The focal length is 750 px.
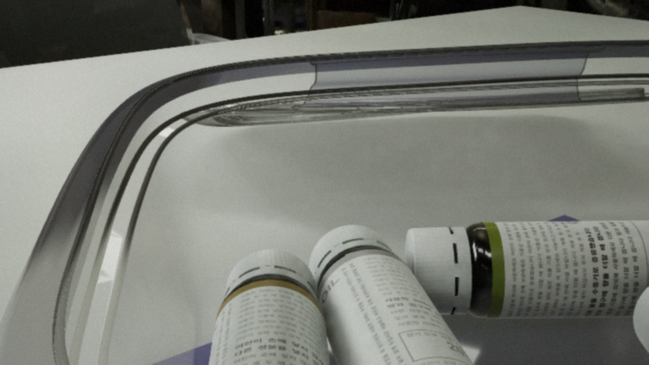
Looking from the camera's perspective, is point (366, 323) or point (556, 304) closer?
point (366, 323)

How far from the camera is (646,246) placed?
17.7 cm

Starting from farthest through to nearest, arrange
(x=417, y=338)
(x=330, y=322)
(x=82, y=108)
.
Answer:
(x=82, y=108) → (x=330, y=322) → (x=417, y=338)

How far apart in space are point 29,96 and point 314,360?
1.150 ft

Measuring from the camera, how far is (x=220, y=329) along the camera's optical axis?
0.149 metres

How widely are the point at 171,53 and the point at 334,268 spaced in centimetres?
42.0

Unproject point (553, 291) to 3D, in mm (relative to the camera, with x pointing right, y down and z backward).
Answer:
(54, 26, -176)

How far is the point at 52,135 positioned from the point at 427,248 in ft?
0.782

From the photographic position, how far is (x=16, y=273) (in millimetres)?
222

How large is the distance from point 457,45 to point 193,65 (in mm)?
203

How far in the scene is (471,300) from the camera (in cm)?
18.0

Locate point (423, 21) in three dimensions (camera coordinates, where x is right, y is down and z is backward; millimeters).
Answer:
(92, -149, -696)

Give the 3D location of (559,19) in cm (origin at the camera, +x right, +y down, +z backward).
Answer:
(21.8, -15.1, -69.5)

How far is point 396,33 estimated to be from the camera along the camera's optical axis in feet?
2.076

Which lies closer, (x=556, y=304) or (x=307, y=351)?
(x=307, y=351)

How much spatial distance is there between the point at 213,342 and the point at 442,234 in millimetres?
64

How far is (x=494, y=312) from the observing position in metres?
0.180

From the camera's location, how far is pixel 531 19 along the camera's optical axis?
69.7cm

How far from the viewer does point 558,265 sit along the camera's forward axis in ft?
0.576

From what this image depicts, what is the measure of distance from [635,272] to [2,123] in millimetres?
315

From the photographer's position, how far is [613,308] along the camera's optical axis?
0.587ft

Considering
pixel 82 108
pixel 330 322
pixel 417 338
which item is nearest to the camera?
pixel 417 338

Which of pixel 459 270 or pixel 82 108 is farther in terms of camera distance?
pixel 82 108
